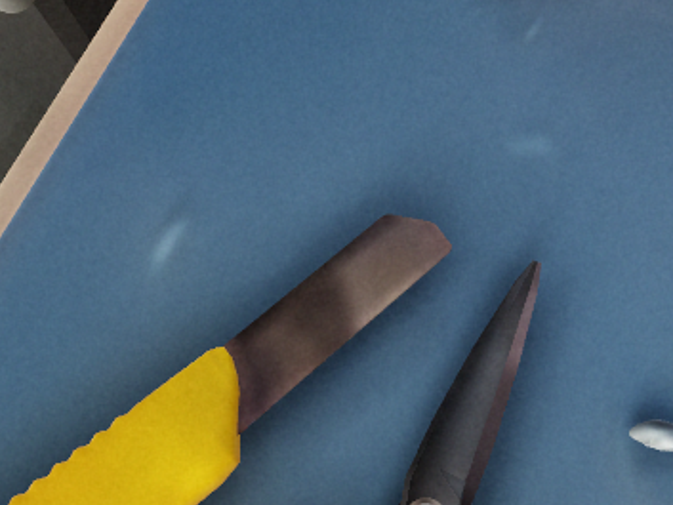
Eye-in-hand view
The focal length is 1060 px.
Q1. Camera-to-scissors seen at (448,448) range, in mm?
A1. ~235 mm.

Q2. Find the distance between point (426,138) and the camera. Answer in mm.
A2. ~267 mm.

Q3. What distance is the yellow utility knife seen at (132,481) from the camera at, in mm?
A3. ~231 mm.

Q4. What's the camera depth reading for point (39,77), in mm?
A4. ~708 mm.

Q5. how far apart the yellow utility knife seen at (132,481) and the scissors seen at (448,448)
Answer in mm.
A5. ~68 mm.

